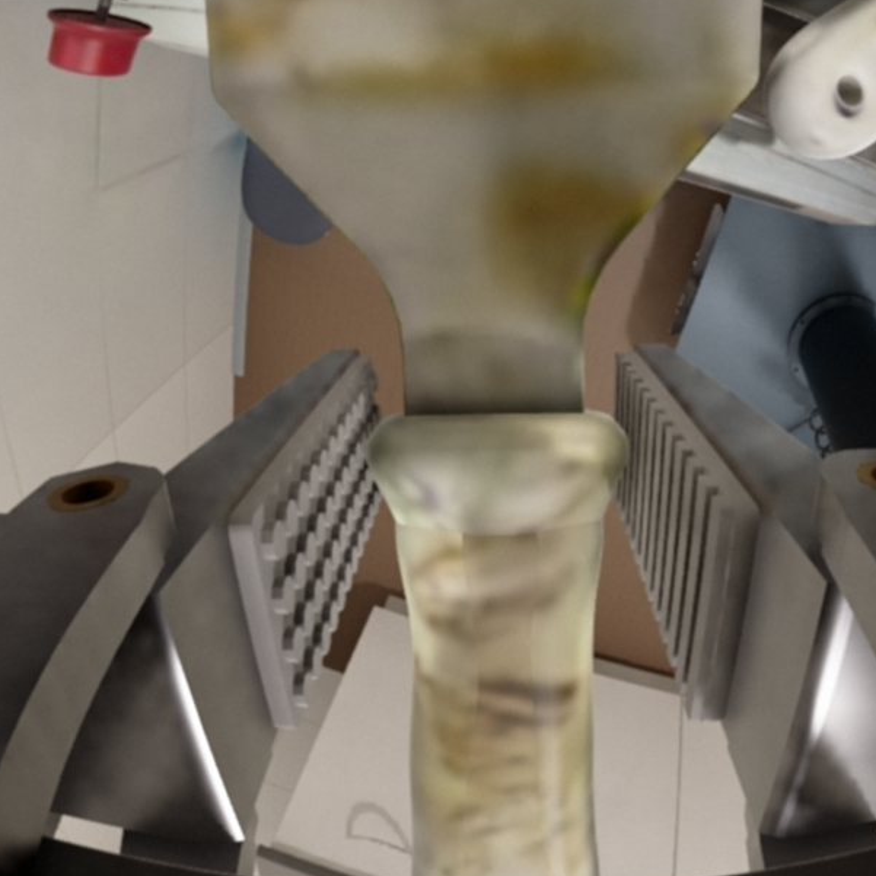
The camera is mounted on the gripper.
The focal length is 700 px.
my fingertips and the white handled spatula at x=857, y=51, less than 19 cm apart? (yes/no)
yes
